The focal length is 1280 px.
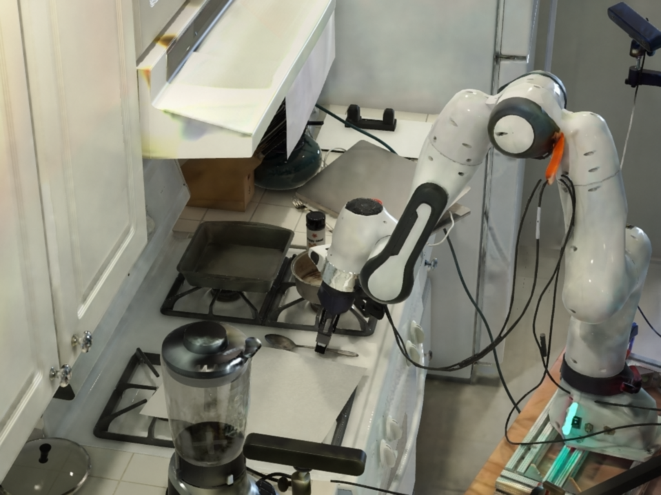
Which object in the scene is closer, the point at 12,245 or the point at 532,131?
the point at 12,245

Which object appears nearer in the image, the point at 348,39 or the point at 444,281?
the point at 348,39

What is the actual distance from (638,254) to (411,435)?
623 mm

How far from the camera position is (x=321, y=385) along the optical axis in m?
2.461

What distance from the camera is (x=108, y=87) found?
178.4 centimetres

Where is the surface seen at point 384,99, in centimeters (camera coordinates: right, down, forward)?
(14.9, -41.0, 355.0)

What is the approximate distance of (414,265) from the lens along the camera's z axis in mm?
2317

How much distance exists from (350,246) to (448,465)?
1.454 metres

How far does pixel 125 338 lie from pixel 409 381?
25.55 inches

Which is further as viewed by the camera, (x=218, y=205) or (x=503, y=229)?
(x=503, y=229)

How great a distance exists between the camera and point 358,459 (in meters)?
1.795

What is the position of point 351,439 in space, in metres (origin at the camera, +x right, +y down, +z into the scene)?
(0.039, 0.355, 2.372)

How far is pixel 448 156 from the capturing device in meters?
2.248

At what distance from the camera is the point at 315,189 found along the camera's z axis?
311.2cm

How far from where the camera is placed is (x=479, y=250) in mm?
3785

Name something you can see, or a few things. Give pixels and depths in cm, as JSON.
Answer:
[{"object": "metal spoon", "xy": [286, 345], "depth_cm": 261.6}, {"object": "stove burner grate", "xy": [268, 319], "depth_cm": 268.0}, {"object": "dark rectangular roasting pan", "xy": [214, 249], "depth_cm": 288.3}]

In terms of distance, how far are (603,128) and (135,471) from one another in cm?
101.0

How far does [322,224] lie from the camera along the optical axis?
112.29 inches
